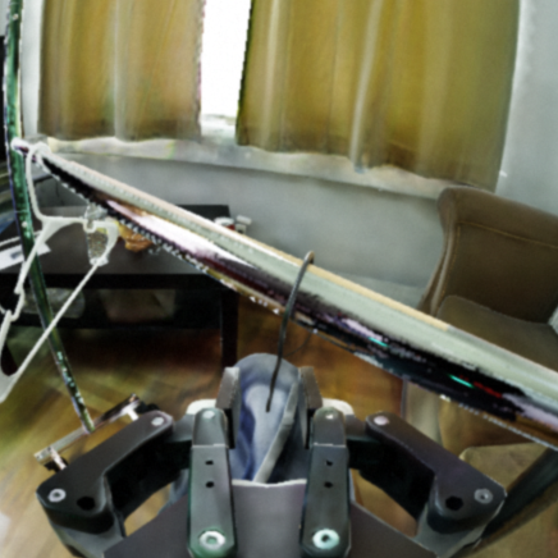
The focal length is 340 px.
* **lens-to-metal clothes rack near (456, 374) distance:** 0.095 m.
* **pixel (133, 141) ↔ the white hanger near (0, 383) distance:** 1.142 m.
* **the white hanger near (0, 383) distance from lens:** 0.282 m.
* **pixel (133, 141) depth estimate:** 1.181 m.
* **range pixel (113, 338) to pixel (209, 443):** 1.335 m.
